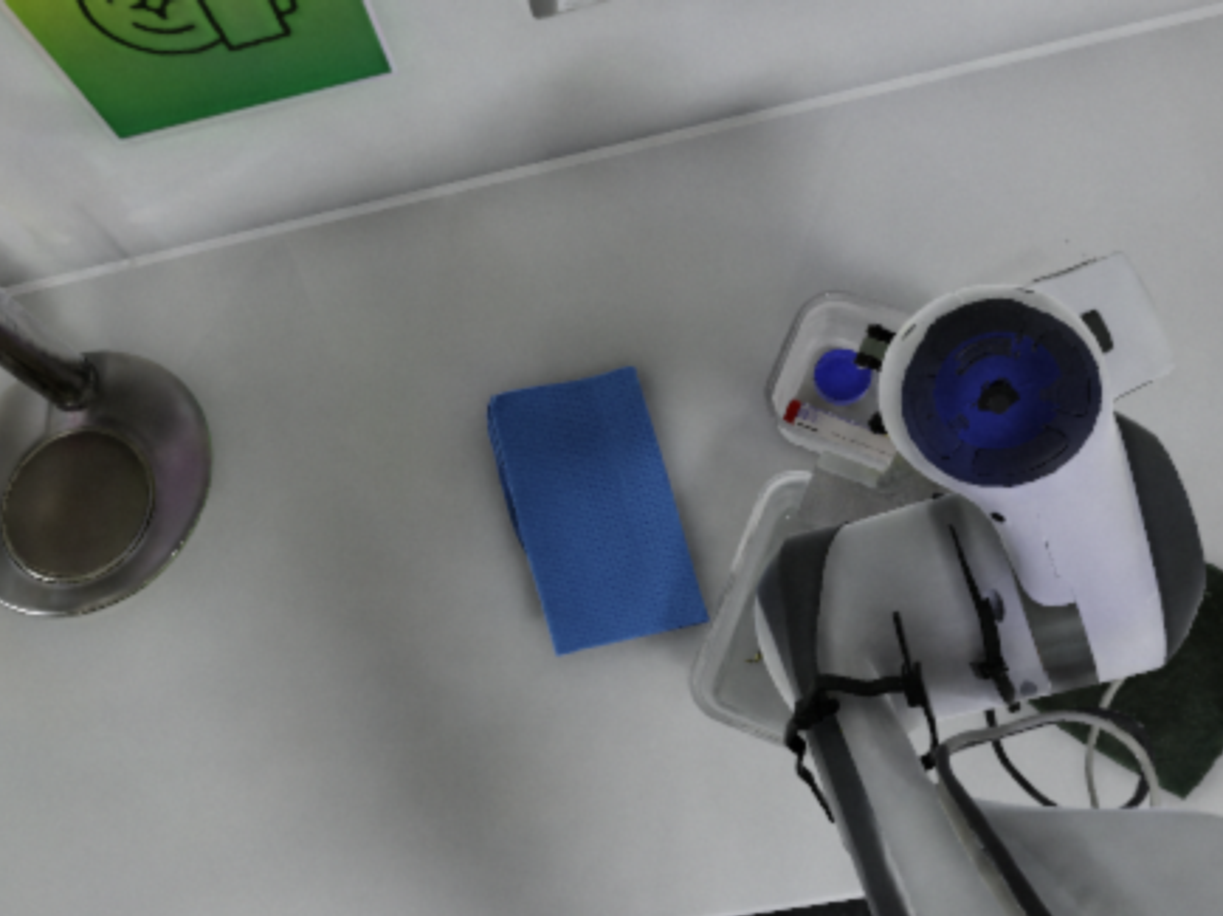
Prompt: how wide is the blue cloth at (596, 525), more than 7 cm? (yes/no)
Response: Yes

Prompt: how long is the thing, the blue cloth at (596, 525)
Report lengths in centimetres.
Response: 19.4 cm

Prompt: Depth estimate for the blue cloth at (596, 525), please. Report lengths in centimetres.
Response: 77.2 cm

